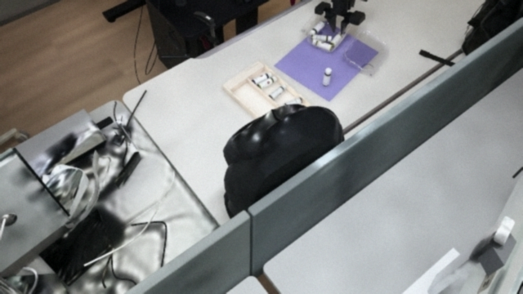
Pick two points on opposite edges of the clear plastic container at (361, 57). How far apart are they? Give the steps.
Real span ≈ 14.9 cm
Edge pixels: (350, 40), (381, 63)
Span in the image = √((381 - 350)² + (63 - 40)²) = 39 px
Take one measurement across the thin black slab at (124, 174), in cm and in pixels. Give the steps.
Real span ≈ 12.9 cm
Edge pixels: (116, 186), (139, 153)
Span in the image = √((139 - 116)² + (186 - 153)²) = 40 px
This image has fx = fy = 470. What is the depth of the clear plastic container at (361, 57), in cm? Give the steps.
Distance from the camera = focal length · real span / span in the image = 470 · 14.9 / 39 = 179.6 cm
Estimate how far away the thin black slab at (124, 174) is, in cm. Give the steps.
Distance from the camera = focal length · real span / span in the image = 470 · 12.9 / 40 = 151.6 cm
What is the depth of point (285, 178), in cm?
109.1
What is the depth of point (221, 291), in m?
1.309
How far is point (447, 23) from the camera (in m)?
1.928
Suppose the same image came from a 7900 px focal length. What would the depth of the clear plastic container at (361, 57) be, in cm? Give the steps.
Distance from the camera = focal length · real span / span in the image = 7900 · 14.9 / 39 = 3018.2 cm
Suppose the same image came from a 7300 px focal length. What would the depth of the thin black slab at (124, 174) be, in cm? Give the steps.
Distance from the camera = focal length · real span / span in the image = 7300 · 12.9 / 40 = 2354.2 cm
